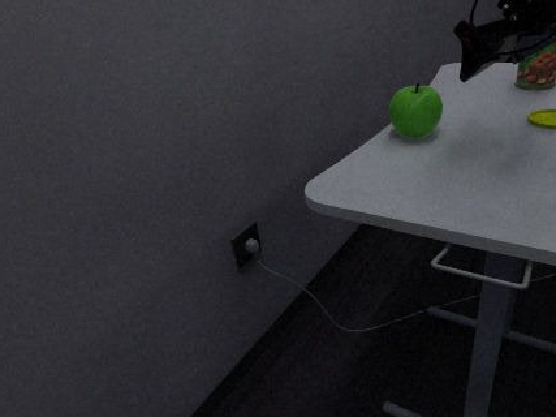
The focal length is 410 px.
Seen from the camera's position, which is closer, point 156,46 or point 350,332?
point 156,46

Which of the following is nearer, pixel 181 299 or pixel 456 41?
pixel 181 299

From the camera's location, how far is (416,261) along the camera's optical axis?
54.81 inches

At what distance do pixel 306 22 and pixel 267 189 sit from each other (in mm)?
420

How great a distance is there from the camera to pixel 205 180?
2.781 feet

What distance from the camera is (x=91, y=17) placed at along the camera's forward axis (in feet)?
1.985

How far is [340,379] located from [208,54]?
822mm

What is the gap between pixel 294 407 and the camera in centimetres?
100.0

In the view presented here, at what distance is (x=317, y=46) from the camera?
107.1cm

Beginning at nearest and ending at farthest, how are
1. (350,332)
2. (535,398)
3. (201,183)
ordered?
1. (201,183)
2. (535,398)
3. (350,332)

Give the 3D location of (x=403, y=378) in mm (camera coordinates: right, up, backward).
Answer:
(312, -424, -1020)

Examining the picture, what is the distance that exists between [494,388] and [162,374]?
760 millimetres

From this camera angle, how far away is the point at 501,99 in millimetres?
730

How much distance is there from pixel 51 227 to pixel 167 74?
1.023 feet

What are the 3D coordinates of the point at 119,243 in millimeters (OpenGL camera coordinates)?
(-269, -59, -716)

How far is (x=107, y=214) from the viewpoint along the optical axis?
0.688 metres

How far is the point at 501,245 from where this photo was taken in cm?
39.6
